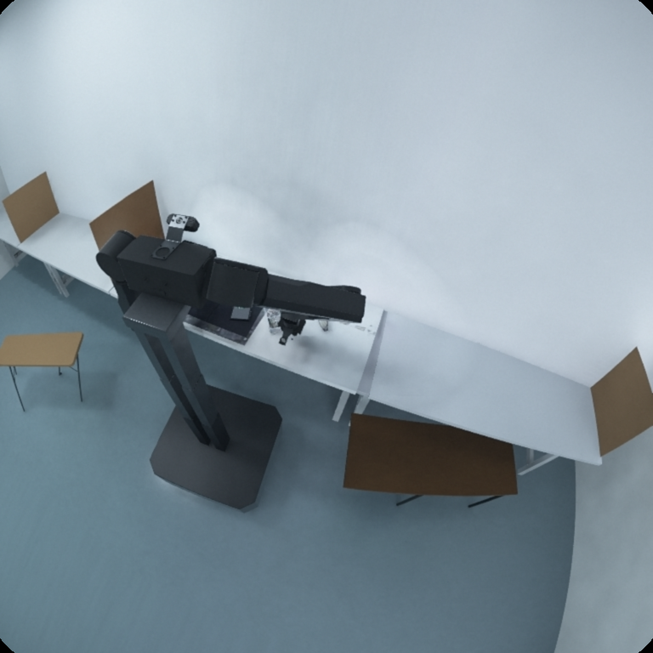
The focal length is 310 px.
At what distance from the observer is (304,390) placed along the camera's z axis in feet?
6.668

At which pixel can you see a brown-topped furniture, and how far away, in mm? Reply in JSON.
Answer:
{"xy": [417, 461], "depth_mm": 1357}

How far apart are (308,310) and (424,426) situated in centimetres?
101.3

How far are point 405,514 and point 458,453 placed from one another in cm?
53.3

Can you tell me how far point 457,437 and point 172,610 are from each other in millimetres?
1818

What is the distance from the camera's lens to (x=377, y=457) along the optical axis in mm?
1353

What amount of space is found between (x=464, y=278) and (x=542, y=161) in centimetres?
61.5

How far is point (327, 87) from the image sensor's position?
34.51 inches

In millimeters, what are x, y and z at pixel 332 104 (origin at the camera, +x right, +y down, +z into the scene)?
(23, -798, 921)

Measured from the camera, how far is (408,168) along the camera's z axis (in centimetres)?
101.9

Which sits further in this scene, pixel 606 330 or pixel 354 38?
pixel 606 330

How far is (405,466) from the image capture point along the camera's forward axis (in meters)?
1.336

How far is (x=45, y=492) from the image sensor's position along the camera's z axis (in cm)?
121.3

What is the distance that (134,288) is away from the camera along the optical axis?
76.2 centimetres

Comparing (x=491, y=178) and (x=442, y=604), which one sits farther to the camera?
(x=442, y=604)

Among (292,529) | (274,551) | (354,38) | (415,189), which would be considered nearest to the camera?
(354,38)

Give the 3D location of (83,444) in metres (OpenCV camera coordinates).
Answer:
(-1.590, 0.771, 1.502)

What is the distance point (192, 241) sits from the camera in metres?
1.672
